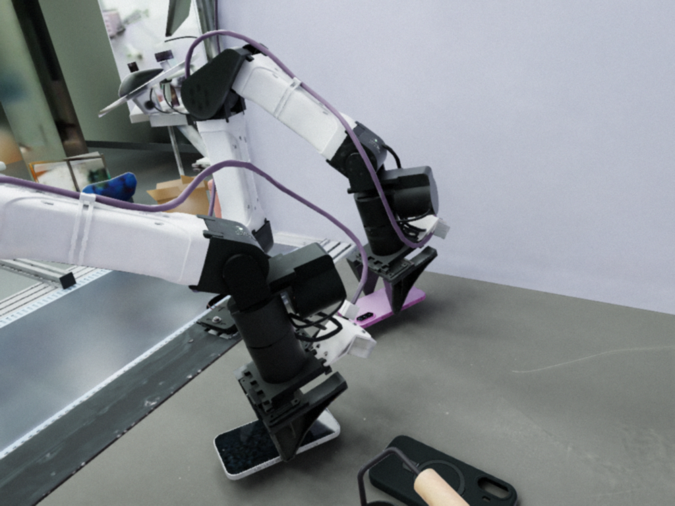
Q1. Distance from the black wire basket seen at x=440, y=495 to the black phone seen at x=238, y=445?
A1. ~35.1 cm

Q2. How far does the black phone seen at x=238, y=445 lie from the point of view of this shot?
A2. ~60.7 cm

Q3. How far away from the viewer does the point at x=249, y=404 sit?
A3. ~71.3 cm

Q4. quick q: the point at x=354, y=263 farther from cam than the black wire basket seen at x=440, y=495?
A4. yes

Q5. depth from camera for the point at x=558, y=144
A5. ~83.4 cm

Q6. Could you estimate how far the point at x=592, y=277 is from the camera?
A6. ~89.7 cm

